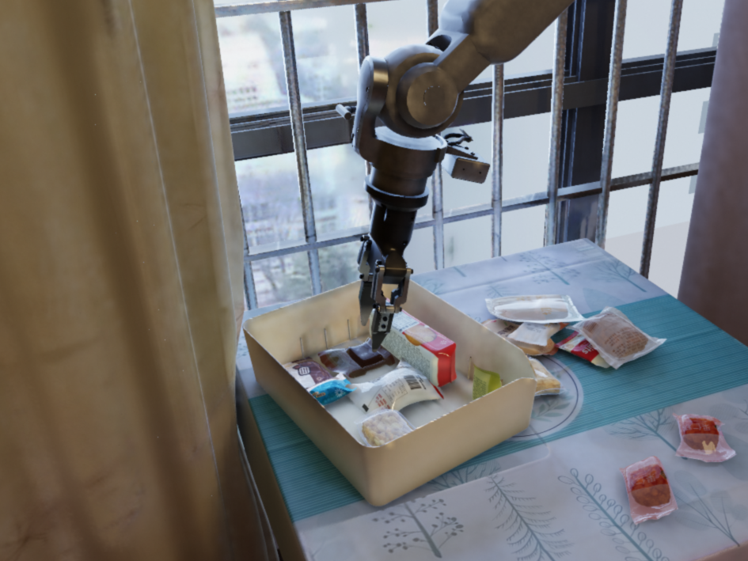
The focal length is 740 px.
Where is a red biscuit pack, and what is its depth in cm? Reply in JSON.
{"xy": [415, 342], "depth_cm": 97.9}
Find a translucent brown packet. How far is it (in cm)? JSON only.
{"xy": [347, 359], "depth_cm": 103.1}
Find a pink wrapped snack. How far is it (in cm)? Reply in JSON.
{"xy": [705, 430], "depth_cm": 85.6}
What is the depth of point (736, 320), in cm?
141.0
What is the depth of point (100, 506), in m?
1.045
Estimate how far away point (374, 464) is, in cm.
77.0
